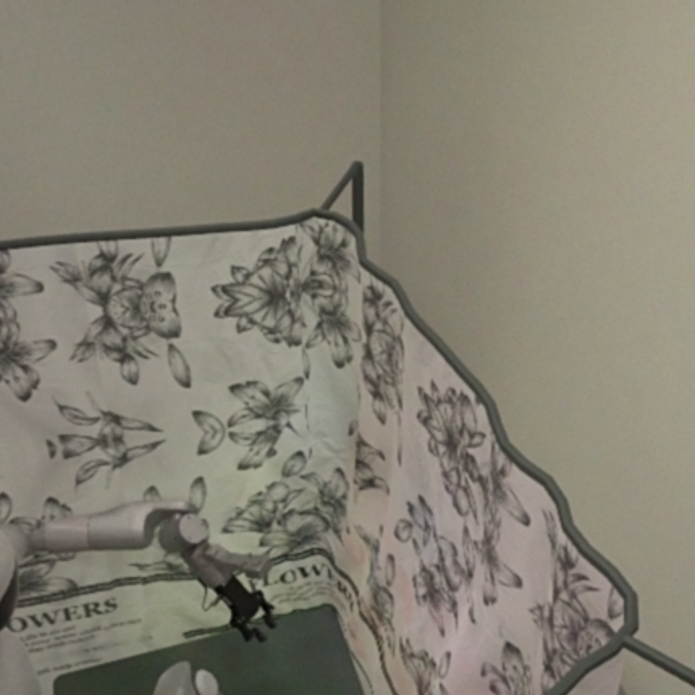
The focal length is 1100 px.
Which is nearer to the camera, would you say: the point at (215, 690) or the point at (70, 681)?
The point at (215, 690)
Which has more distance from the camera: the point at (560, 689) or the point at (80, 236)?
The point at (80, 236)
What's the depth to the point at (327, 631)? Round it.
2.4 metres
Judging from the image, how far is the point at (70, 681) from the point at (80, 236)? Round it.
1.0 metres
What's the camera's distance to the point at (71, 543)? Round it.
2.1 metres
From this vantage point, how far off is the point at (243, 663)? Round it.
2.3 metres
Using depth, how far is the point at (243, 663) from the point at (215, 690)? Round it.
0.4 metres
